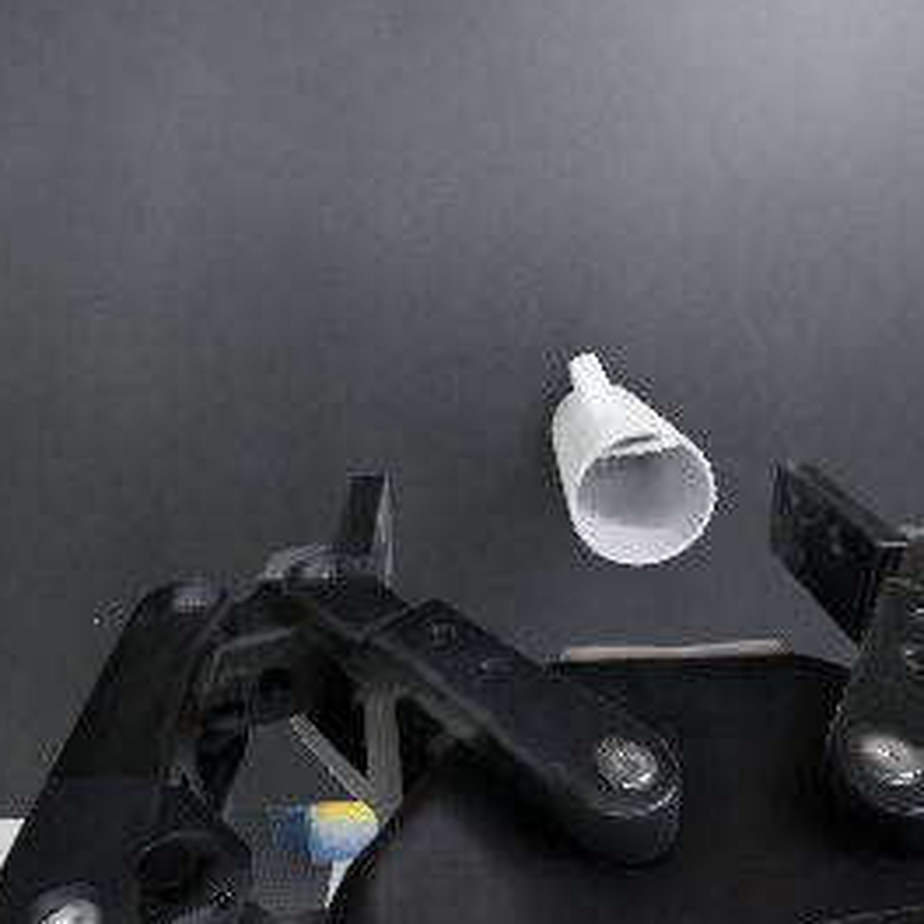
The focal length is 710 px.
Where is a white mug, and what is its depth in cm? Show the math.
Location: (659, 523)
Edges: (570, 512), (662, 420)
Apparent size = √((662 - 570)² + (512 - 420)²) = 130 px
Real size ≈ 7.6 cm
Distance = focal length · real size / apparent size = 710 · 7.6 / 130 = 41.5 cm
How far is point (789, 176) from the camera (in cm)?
48.9
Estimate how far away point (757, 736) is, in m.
0.079
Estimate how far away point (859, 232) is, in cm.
50.0
